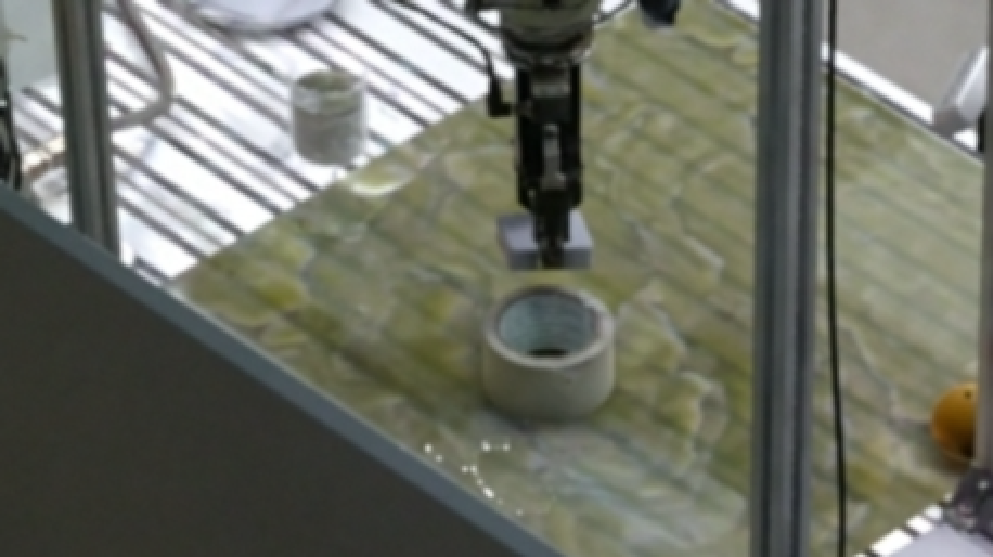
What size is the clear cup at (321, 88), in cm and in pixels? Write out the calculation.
Physical size ~ 10.1 cm
Endpoints: (321, 41), (321, 168)
Size in the image = 168 - 41 = 127 px
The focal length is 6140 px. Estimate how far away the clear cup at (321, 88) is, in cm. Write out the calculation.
Distance from the camera = focal length * physical size / size in the image = 6140 * 10.1 / 127 = 488.3 cm
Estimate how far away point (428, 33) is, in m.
5.039
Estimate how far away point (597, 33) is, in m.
5.037
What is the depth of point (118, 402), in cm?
357.1
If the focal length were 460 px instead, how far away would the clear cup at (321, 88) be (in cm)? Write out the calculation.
Distance from the camera = focal length * physical size / size in the image = 460 * 10.1 / 127 = 36.6 cm
